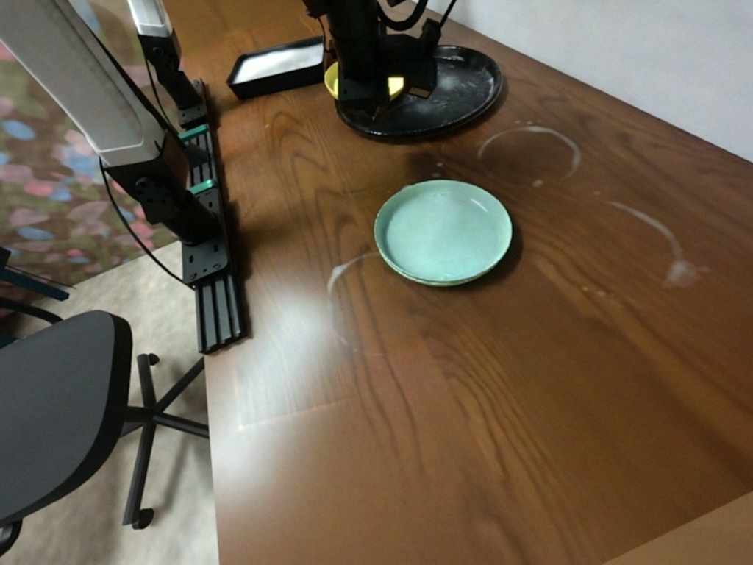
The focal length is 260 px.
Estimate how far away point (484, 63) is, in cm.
58.7
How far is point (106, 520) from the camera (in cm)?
93.7
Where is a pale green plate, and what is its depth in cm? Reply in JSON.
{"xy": [448, 229], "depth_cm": 38.4}
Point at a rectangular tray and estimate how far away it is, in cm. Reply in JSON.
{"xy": [301, 54], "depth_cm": 75.2}
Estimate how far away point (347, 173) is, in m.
0.499
